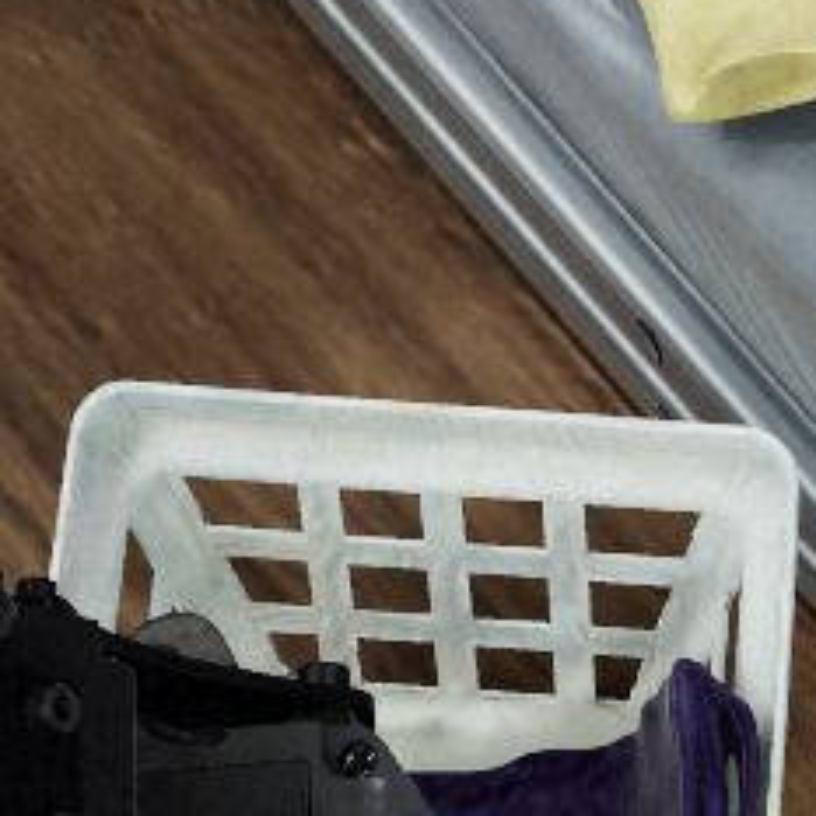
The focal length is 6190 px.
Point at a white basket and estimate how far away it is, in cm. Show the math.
Position in the image: (292, 443)
Opposite edges: (52, 566), (791, 623)
Size in pixels = sqrt((791 - 52)**2 + (623 - 566)**2) = 741 px
True size ~ 9.9 cm
Depth = focal length * true size / size in pixels = 6190 * 9.9 / 741 = 82.7 cm
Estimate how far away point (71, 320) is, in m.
0.901
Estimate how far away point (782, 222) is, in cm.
80.8
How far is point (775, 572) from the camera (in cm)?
82.4
